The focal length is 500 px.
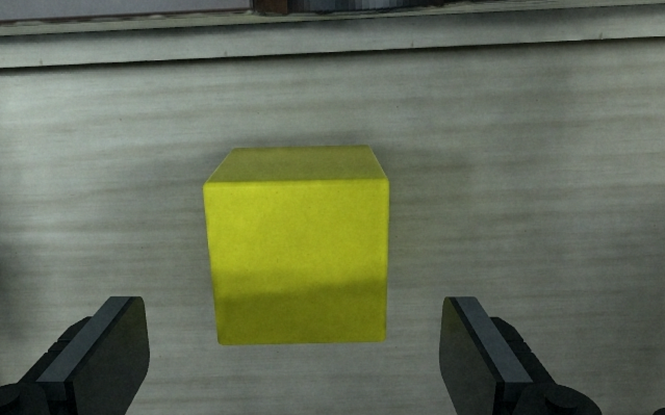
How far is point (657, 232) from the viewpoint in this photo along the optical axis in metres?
0.192

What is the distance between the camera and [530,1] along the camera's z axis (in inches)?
3.90

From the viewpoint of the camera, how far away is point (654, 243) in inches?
7.62

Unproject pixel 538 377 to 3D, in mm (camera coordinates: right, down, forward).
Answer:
(40, 33, 98)

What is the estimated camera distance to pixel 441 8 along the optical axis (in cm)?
10.8

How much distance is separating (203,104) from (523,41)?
4.03 inches

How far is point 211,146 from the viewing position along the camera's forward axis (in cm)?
17.7

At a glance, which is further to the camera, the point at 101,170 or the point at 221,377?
the point at 221,377

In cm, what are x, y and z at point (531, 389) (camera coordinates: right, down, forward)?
(3.4, 3.1, 8.6)

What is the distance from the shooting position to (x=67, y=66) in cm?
16.7

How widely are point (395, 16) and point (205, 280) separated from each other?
11.9 cm

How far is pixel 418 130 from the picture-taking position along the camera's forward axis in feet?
0.583

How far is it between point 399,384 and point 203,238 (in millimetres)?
101

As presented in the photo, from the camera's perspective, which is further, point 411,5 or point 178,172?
point 178,172

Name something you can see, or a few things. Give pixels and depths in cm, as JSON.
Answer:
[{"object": "yellow block", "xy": [270, 265], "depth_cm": 13.7}]

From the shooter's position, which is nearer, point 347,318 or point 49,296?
point 347,318

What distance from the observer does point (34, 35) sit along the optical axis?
0.127m

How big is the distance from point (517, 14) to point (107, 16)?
0.316 feet
